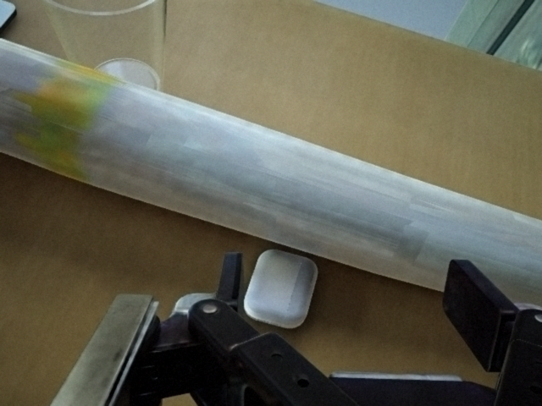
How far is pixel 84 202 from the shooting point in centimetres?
32.4

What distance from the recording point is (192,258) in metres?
0.32

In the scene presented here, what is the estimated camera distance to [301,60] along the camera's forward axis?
0.42 meters

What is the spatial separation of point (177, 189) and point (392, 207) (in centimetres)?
14.0

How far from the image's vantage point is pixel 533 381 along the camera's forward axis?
87 millimetres

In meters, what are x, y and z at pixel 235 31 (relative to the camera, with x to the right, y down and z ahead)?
(-0.036, -0.171, 0.431)

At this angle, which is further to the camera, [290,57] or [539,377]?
[290,57]

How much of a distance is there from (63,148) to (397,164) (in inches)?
10.45

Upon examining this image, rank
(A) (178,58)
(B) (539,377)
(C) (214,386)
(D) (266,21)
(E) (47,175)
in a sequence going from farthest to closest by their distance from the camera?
(D) (266,21) > (A) (178,58) > (E) (47,175) > (C) (214,386) > (B) (539,377)

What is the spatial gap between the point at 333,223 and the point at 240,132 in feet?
0.28

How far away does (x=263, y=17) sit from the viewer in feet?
1.47

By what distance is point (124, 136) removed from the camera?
27.1 cm

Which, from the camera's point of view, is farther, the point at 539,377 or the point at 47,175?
the point at 47,175

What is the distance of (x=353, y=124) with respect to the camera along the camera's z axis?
39.5 centimetres

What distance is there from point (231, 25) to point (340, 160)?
0.733 ft

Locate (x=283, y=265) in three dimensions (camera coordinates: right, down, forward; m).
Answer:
(0.009, 0.043, 0.299)

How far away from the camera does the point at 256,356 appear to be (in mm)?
90
